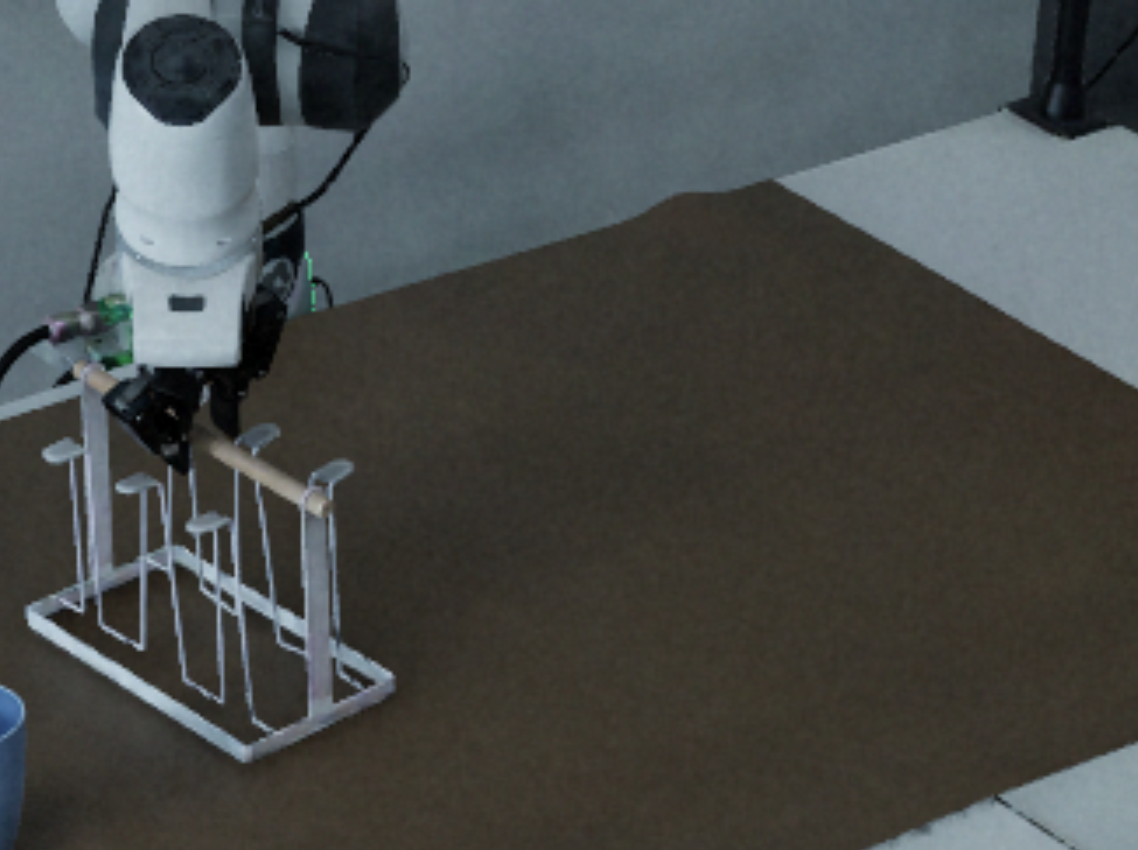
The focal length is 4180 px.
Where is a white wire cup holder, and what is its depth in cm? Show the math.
Location: (99, 550)
Endpoints: (167, 716), (271, 424)
Size in pixels = √((271 − 167)² + (716 − 424)²) = 310 px
Actual size ≈ 20.2 cm
Depth = focal length × actual size / size in pixels = 4180 × 20.2 / 310 = 272.4 cm
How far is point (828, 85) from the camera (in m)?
4.280
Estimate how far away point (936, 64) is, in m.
4.364
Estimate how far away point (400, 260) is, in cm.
403.5
